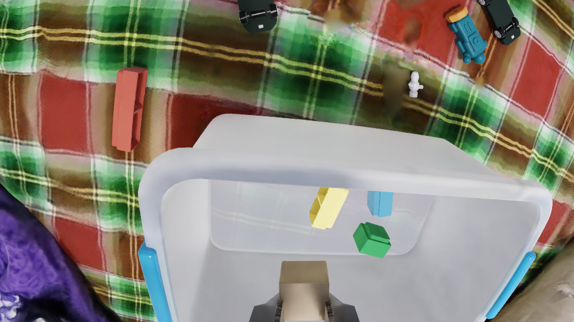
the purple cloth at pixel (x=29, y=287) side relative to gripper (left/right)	left
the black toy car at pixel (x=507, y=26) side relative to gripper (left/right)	right
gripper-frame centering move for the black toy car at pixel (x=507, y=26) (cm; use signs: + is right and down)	19, -21
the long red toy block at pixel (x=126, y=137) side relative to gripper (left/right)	left
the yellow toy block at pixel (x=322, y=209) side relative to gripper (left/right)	right
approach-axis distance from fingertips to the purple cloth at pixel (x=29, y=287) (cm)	7
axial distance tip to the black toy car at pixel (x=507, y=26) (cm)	6
